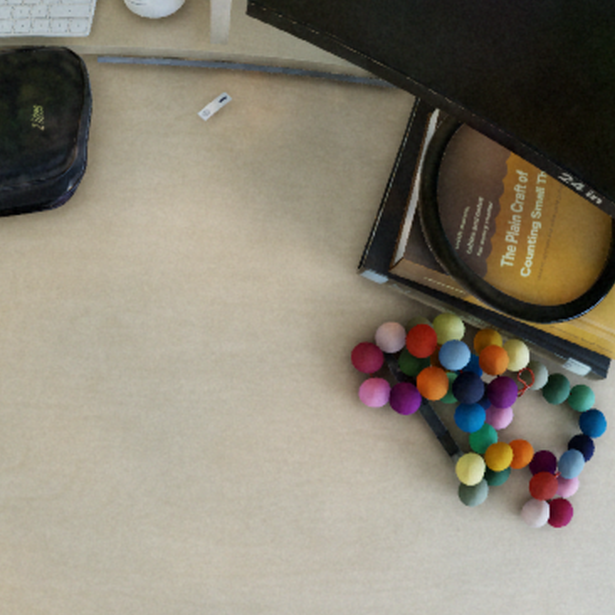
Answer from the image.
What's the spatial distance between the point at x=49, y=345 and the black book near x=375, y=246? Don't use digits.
twelve inches
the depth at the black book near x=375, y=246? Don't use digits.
twenty-two inches
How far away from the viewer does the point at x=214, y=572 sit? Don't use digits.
twenty inches
